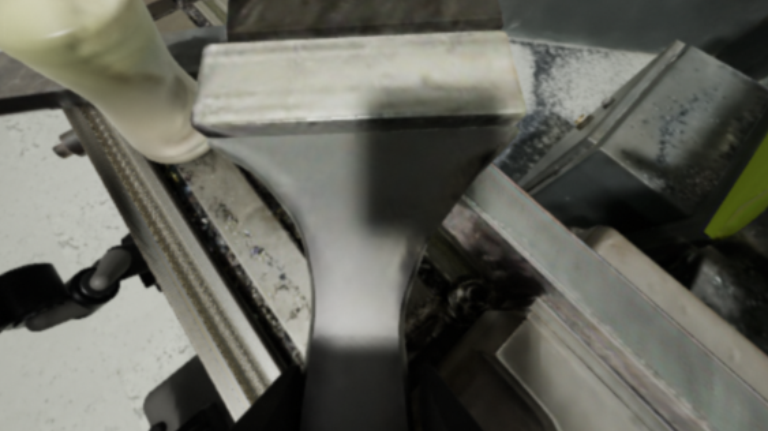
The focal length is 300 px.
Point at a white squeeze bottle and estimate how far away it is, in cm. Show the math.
Pixel: (127, 63)
Endpoints: (76, 93), (144, 2)
Apparent span = sqrt((144 - 76)^2 + (93 - 2)^2) = 114 px
True span ≈ 7.5 cm
Distance = focal length * true span / apparent span = 300 * 7.5 / 114 = 19.7 cm
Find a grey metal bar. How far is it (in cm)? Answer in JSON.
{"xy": [501, 232], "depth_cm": 14.1}
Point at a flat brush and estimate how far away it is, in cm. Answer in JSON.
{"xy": [423, 78], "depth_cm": 9.6}
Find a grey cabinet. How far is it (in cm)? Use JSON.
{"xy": [573, 149], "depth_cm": 59.5}
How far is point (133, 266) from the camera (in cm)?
47.8
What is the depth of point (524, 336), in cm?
14.7
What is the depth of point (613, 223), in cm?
62.5
